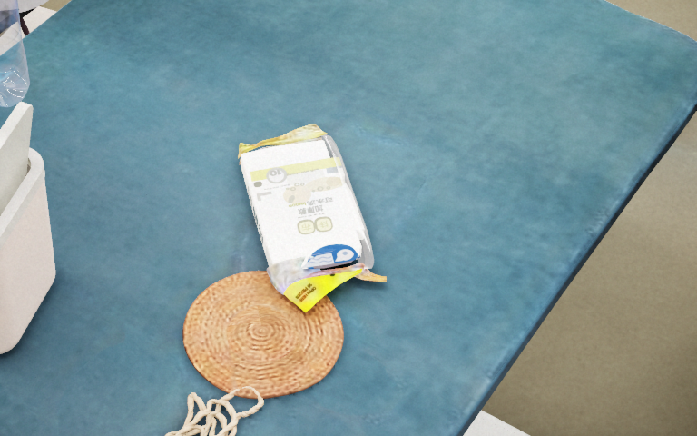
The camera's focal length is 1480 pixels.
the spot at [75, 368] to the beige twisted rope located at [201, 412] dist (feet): 0.5
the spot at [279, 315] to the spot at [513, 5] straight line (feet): 1.9
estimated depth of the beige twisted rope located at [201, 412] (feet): 4.6
